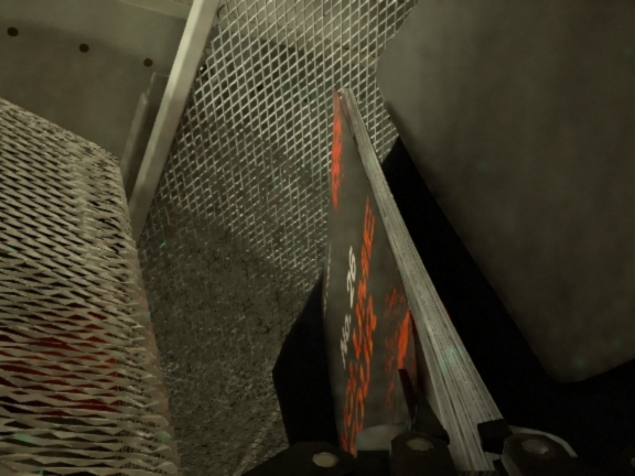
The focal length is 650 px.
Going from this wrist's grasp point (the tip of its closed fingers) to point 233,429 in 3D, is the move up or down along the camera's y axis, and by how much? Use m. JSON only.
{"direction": "down", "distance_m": 0.142}

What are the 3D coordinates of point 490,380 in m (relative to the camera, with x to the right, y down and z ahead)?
(0.069, 0.057, 0.257)

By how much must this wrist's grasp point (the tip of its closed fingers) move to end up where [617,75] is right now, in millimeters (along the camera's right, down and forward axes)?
(53, -88, 8)

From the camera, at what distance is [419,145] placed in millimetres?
293

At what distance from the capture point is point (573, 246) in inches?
7.89

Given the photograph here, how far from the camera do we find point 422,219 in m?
0.30

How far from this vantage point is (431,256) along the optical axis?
0.29 meters

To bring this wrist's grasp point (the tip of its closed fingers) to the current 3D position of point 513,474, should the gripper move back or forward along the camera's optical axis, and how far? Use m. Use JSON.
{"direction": "back", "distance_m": 0.051}

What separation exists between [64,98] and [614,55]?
27.1 cm

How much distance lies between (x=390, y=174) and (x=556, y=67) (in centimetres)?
13.8

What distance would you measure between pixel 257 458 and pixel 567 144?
53.2 cm

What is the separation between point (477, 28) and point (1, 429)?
201mm

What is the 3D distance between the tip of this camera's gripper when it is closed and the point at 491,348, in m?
0.10

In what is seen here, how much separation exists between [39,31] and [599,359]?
284 millimetres

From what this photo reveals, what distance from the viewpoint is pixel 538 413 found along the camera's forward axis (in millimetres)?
237

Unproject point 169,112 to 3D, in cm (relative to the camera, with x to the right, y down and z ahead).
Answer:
(-7.6, -6.4, 33.7)

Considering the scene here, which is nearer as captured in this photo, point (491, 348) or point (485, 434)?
point (485, 434)

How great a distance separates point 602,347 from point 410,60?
0.506 ft

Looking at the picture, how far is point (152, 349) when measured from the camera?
0.22 meters

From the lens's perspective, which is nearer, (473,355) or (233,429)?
(473,355)

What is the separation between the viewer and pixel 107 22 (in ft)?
1.06

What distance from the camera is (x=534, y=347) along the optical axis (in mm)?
233

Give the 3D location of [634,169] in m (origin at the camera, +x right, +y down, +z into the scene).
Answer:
(0.087, -0.019, 0.177)

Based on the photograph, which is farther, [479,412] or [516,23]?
[516,23]

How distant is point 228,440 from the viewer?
25.44 inches

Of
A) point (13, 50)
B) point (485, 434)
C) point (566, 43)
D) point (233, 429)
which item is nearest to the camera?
point (485, 434)

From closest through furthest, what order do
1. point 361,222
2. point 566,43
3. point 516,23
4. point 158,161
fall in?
point 566,43 → point 516,23 → point 361,222 → point 158,161
